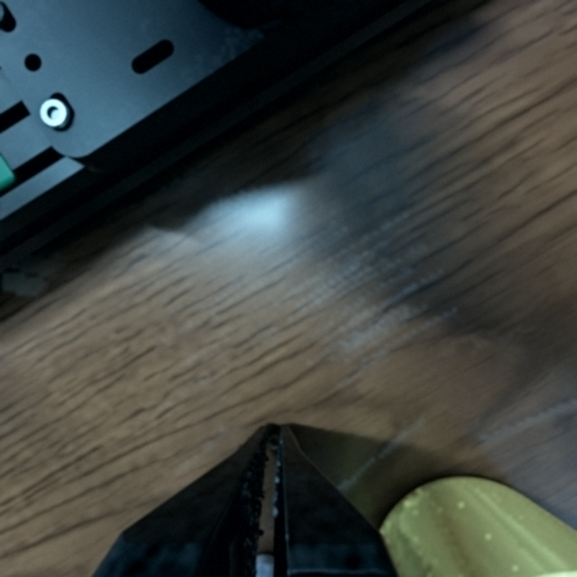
Operator: How far is the surface at (345,112) from me, looking through this camera in metres? A rough figure will do. Digits only.
Robot: 0.11
Operator: What depth does the camera see the surface at (341,432) at in metres? A rough figure will do. Digits only.
Robot: 0.12
Operator: Taking depth into account, what's the distance between the surface at (38,383) and the surface at (341,432) in metres? A rough figure will do. Digits only.
Robot: 0.17
Operator: Report the depth value at the surface at (74,213). (Unit: metres) A rough figure will do. Digits only.
Robot: 0.09
Operator: How far away does the surface at (388,12) sit from the point where this was shot in metres? A rough figure will do. Digits only.
Robot: 0.09
Operator: the depth at the surface at (99,383) in metres? A rough figure will do. Digits only.
Robot: 0.12
